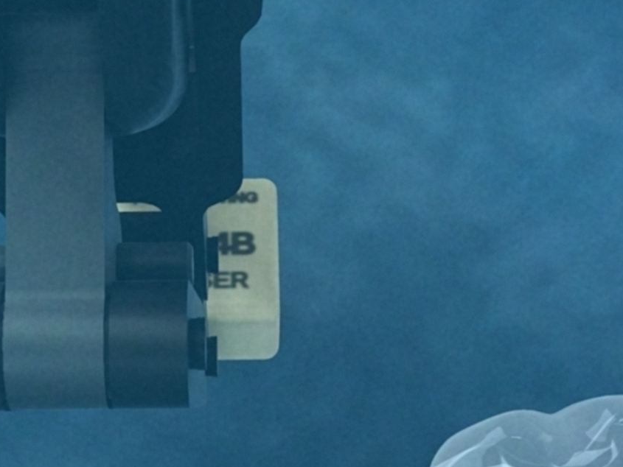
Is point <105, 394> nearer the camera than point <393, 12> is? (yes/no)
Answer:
yes
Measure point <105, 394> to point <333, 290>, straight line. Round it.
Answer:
~7 inches
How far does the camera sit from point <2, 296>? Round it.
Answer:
~6 inches
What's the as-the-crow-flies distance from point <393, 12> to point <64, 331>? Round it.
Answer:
~9 inches
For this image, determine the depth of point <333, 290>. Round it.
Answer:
~13 inches
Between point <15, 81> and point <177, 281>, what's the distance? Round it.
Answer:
~1 inch
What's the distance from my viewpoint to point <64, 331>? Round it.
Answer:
~6 inches
